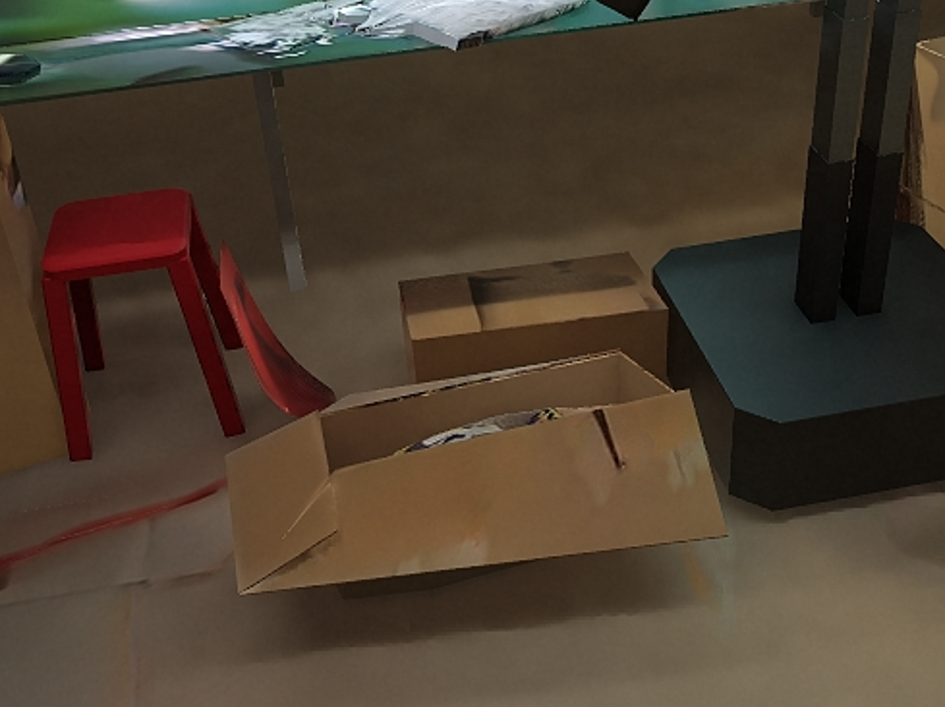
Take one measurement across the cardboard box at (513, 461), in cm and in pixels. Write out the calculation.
Actual size ≈ 83.8 cm
Endpoints: (228, 496), (703, 439)
Size in pixels = √((703 - 228)² + (496 - 439)²) = 478 px
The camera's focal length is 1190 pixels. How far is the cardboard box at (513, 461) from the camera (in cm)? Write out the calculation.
Distance = focal length · actual size / size in pixels = 1190 · 83.8 / 478 = 208.6 cm
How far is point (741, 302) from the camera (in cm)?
237.7
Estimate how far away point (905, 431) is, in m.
2.125
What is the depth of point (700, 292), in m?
2.415
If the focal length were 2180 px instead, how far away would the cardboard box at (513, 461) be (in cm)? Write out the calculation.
Distance = focal length · actual size / size in pixels = 2180 · 83.8 / 478 = 382.2 cm
